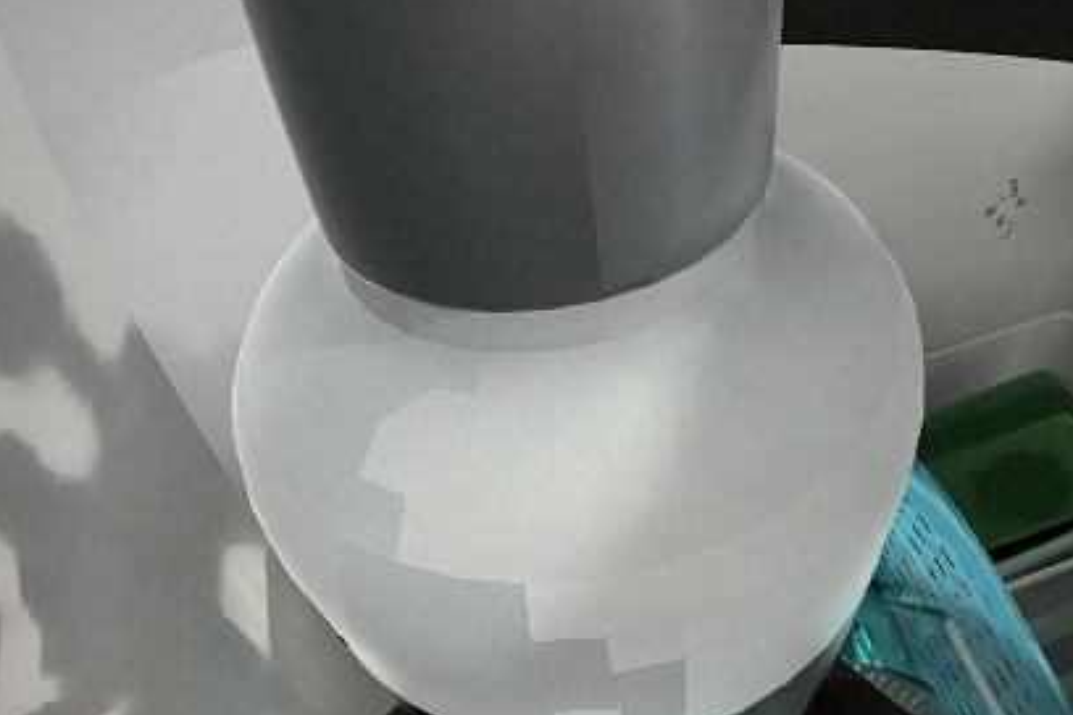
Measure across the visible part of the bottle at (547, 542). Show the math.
Real size ≈ 3.6 cm
Endpoints: (294, 582), (906, 487)
Size in the image = √((906 − 294)² + (582 − 487)²) = 619 px
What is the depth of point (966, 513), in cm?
35.8
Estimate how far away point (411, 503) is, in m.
0.04
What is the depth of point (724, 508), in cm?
3.8
